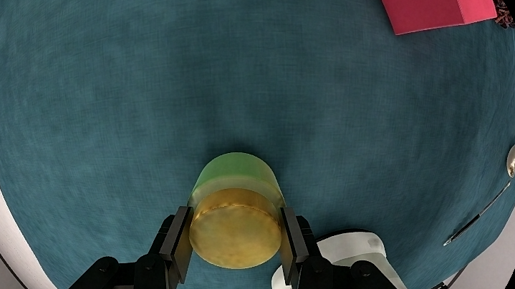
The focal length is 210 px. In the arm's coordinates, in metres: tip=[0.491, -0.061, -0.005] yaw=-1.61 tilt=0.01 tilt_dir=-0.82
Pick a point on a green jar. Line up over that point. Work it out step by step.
Green jar: pixel (210, 181)
Going straight down, the gripper lands at: (237, 190)
Offset right in the picture ≈ -0.013 m
Offset up in the picture ≈ 0.024 m
Picture right, in the arm's axes = (cos(yaw), sin(yaw)) = (cos(-1.61), sin(-1.61)) = (-0.039, -0.999)
Picture up, in the arm's axes = (-sin(yaw), cos(yaw)) = (0.999, -0.039)
Move = offset right × picture right + offset up × picture up = -0.013 × (-0.039, -0.999) + 0.024 × (0.999, -0.039) = (0.024, 0.012) m
New position = tip + move = (0.491, -0.061) + (0.024, 0.012) = (0.515, -0.049) m
Length of the move = √(0.024² + 0.012²) = 0.027 m
Lined up before moving (within 0.02 m)? 0.027 ≥ 0.02, so no
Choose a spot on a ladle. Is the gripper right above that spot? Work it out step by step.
Ladle: pixel (448, 241)
Going straight down, the gripper lands at: (237, 190)
Offset right in the picture ≈ 0.352 m
Offset up in the picture ≈ -0.143 m
Picture right, in the arm's axes = (cos(yaw), sin(yaw)) = (cos(-1.61), sin(-1.61)) = (-0.039, -0.999)
Picture up, in the arm's axes = (-sin(yaw), cos(yaw)) = (0.999, -0.039)
Move = offset right × picture right + offset up × picture up = 0.352 × (-0.039, -0.999) + (-0.143) × (0.999, -0.039) = (-0.157, -0.346) m
New position = tip + move = (0.491, -0.061) + (-0.157, -0.346) = (0.334, -0.407) m
Length of the move = √((-0.157)² + (-0.346)²) = 0.380 m
Lined up (within 0.02 m)? 0.380 ≥ 0.02, so no
